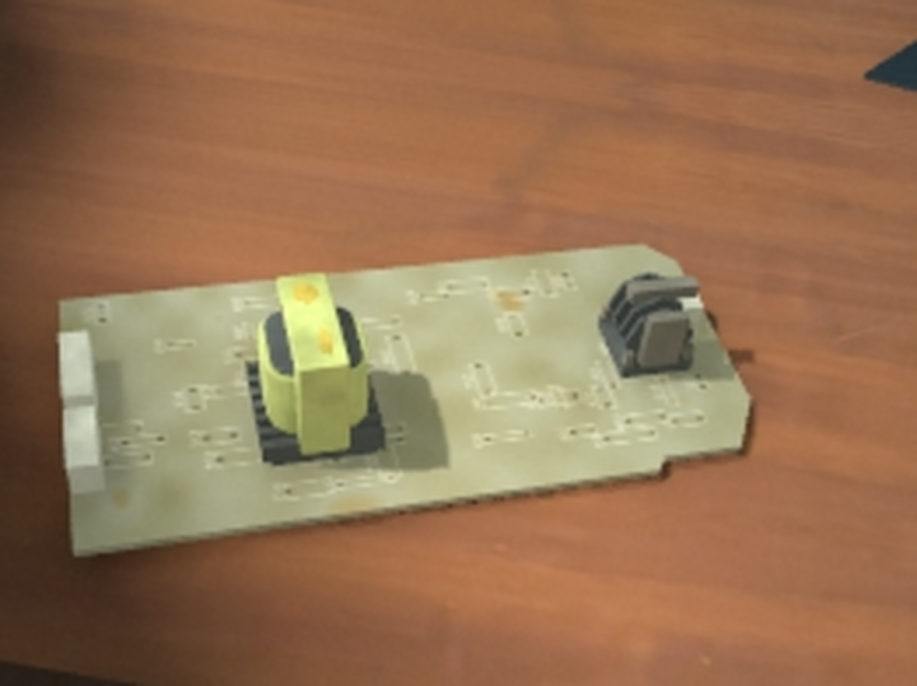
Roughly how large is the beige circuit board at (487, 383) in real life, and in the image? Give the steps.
Real size: about 13.2 cm
Endpoints: (63, 428), (727, 358)
Size in the image = sqrt((727 - 63)^2 + (428 - 358)^2) = 668 px
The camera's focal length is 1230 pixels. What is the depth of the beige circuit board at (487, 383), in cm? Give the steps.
Distance from the camera = focal length * real size / size in the image = 1230 * 13.2 / 668 = 24.3 cm
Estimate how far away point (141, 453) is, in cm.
22.7
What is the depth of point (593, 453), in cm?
23.6
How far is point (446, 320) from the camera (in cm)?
25.7
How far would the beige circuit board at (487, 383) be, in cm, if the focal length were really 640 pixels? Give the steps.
Distance from the camera = focal length * real size / size in the image = 640 * 13.2 / 668 = 12.6 cm
